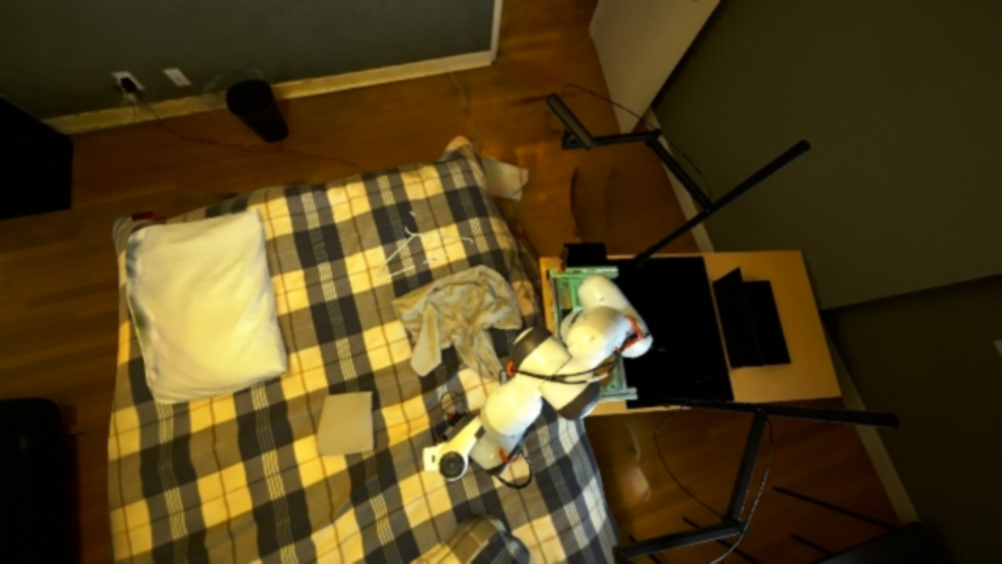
Need to know how long the white pillow at x=185, y=296 is before moving on. Answer in a sentence.
Answer:
My estimate is 0.65 m.
Estimate how far from the lens the white pillow at x=185, y=296 is. Tell me briefly.
Answer:
1.28 m from the camera.
Range to the laptop at x=746, y=328? Tell me briefly.
Answer:
1.29 m from the camera.
